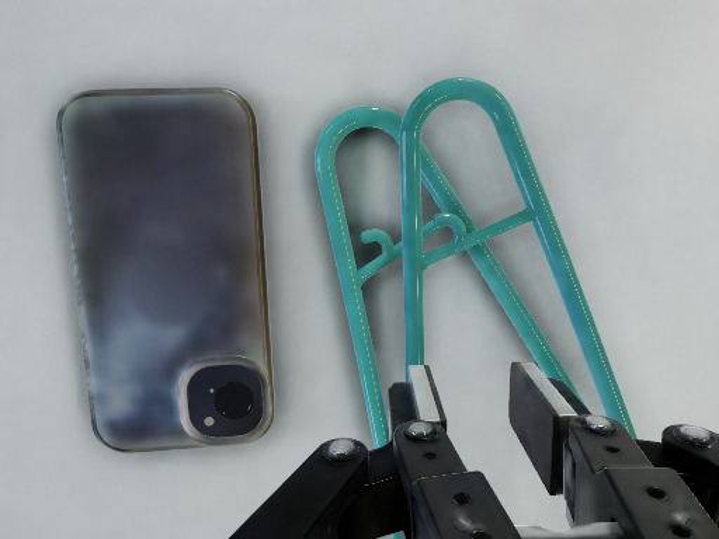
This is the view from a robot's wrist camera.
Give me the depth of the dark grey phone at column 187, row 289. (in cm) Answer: Approx. 21.4 centimetres
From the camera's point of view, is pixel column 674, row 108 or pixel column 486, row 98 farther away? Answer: Pixel column 674, row 108
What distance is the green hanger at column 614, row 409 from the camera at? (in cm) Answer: Approx. 21.9 centimetres
